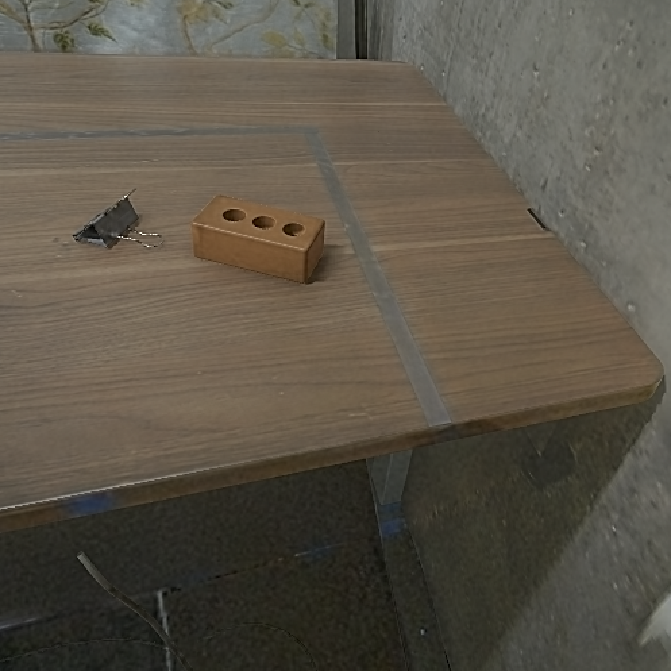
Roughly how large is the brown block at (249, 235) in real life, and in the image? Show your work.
True size ≈ 12.0 cm
Edge pixels: (191, 221), (322, 253)
Size in pixels = √((322 − 191)² + (253 − 221)²) = 135 px
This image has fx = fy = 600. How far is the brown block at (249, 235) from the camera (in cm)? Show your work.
Distance = focal length × true size ÷ size in pixels = 600 × 12.0 ÷ 135 = 53.3 cm
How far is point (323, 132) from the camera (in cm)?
79.6
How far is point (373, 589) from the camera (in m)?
1.197
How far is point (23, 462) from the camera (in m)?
0.383
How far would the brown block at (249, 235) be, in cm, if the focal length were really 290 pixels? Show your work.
Distance = focal length × true size ÷ size in pixels = 290 × 12.0 ÷ 135 = 25.8 cm
